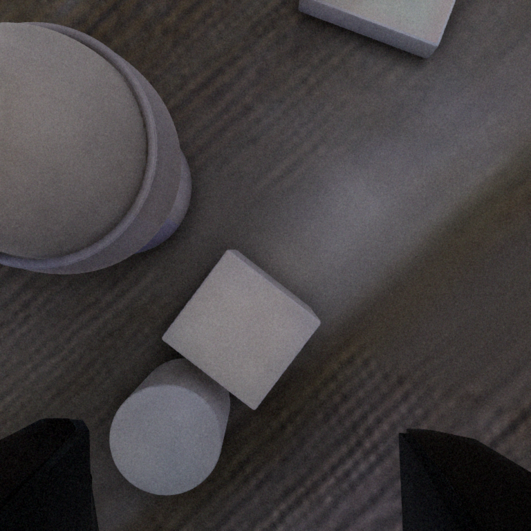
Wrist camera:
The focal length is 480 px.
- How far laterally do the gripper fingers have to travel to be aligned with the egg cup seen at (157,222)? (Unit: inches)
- Left 0.8 inches.
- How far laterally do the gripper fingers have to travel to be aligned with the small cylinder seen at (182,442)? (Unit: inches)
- Left 0.7 inches.
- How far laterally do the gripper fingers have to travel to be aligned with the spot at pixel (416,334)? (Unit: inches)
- Right 2.0 inches.
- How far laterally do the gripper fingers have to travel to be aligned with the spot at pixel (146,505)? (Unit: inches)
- Left 1.4 inches.
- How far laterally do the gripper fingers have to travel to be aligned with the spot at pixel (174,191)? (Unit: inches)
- Left 0.7 inches.
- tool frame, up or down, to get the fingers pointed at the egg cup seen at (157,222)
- Up.
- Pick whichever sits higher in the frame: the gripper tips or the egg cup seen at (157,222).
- The egg cup seen at (157,222).
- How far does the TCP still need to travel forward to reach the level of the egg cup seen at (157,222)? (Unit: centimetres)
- 2.2 centimetres.
